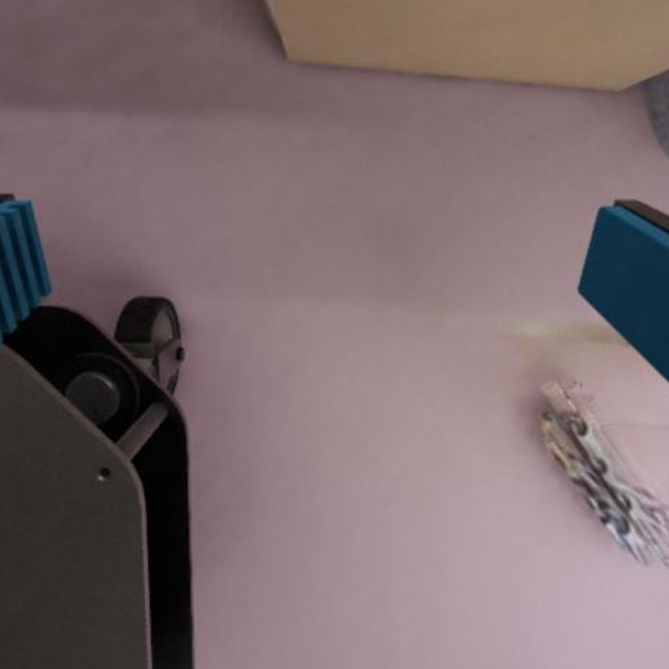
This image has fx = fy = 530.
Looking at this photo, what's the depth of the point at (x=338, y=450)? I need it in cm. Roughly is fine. 87 centimeters
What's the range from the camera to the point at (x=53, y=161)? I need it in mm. 761 millimeters
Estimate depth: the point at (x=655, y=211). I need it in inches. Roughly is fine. 3 inches
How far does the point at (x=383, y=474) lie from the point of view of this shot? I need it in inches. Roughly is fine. 35 inches
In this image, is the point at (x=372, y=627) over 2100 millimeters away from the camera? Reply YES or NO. NO
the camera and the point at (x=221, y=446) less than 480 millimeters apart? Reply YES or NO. NO
